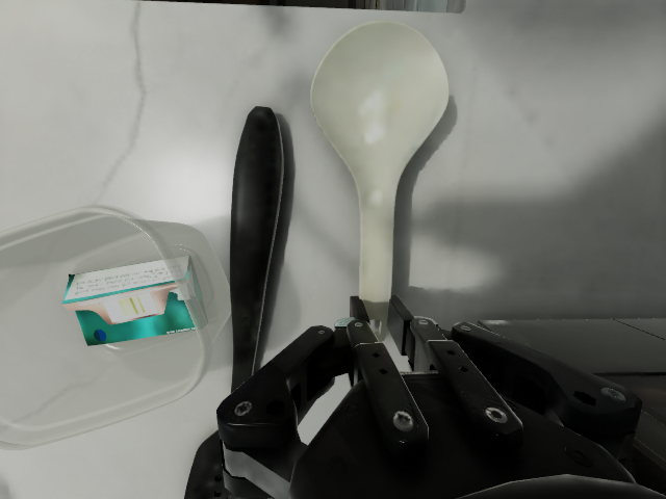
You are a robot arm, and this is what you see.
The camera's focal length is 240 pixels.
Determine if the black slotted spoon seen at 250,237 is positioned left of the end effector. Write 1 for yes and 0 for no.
1
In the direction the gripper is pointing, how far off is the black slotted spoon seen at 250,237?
1.6 cm
